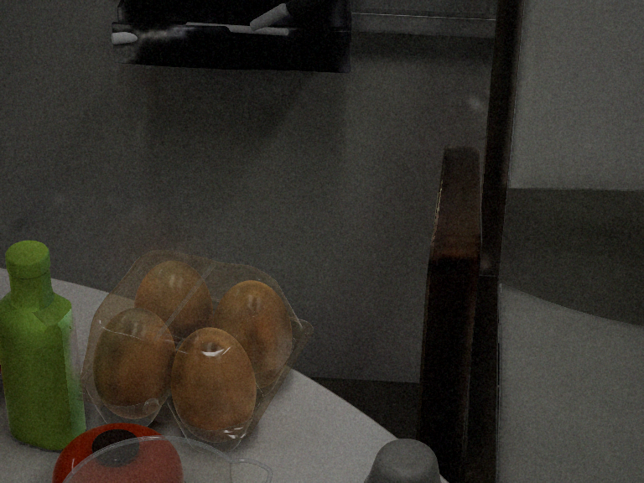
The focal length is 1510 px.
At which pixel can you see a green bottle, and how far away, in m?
[36, 397], 0.774 m

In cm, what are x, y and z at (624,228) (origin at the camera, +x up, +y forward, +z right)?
(1.5, 168.4, 33.7)

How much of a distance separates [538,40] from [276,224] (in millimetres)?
412

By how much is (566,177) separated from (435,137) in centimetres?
19.9

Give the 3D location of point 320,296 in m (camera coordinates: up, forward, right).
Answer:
(-0.064, 1.765, -0.001)

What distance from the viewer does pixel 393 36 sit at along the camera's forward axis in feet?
5.15

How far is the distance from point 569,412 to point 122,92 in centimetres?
60.7

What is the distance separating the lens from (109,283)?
1.77 metres

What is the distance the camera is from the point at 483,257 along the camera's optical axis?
150.5 cm

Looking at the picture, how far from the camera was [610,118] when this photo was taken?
1466 mm

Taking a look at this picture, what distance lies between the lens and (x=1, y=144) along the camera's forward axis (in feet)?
5.50

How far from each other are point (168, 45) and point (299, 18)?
141mm

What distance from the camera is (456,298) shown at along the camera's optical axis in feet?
3.78

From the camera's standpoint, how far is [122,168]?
1683 mm

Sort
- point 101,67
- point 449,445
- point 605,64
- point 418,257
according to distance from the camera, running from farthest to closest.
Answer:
point 418,257 → point 101,67 → point 605,64 → point 449,445

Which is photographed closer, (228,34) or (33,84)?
(228,34)

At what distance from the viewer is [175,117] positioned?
1.64 metres

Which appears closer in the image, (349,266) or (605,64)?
(605,64)
